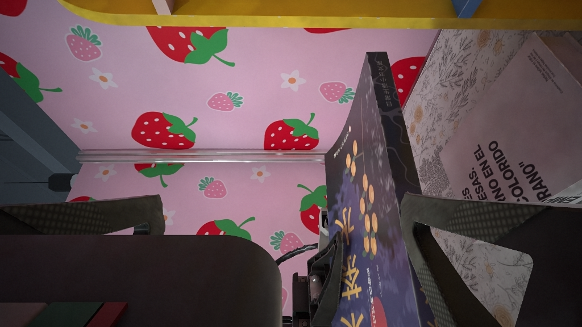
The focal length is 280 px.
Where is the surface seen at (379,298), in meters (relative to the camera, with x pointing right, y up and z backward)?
(0.054, -0.083, -0.174)

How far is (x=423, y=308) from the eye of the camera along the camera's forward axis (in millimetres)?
118

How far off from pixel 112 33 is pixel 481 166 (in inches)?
27.81

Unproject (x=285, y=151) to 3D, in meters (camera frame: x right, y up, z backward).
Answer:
(-0.019, 0.038, -0.894)

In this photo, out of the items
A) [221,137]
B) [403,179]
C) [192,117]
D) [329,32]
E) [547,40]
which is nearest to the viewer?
[403,179]

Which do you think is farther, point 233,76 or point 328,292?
point 233,76

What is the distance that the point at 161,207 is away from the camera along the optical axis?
0.355 feet

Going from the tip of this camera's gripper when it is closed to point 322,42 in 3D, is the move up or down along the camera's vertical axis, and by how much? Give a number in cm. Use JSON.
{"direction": "up", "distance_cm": 27.5}

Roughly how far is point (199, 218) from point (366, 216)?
0.69m

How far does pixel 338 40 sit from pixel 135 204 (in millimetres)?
598

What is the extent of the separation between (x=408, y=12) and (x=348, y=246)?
0.21m

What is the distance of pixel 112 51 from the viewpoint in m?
0.62

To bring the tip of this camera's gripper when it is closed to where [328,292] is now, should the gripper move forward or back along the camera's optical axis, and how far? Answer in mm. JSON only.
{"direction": "forward", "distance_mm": 123}

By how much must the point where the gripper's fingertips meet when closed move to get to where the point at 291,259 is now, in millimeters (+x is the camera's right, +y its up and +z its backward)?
(5, -231, -629)

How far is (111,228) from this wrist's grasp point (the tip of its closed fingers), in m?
0.06

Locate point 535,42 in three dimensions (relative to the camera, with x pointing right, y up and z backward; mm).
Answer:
(252, 125, -294)

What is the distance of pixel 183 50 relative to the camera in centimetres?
62.0

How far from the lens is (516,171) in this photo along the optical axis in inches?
12.53

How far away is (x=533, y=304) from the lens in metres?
0.05

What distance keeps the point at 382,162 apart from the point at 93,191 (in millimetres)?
941

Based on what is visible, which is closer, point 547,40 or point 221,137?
point 547,40

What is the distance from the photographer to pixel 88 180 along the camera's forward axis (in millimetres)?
867

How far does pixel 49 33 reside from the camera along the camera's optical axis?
0.58 metres

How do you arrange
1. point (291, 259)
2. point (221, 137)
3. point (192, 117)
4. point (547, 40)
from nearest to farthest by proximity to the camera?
point (547, 40), point (291, 259), point (192, 117), point (221, 137)

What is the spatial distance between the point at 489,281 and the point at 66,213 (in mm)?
514

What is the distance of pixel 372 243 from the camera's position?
0.616 ft

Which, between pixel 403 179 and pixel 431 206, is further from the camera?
pixel 403 179
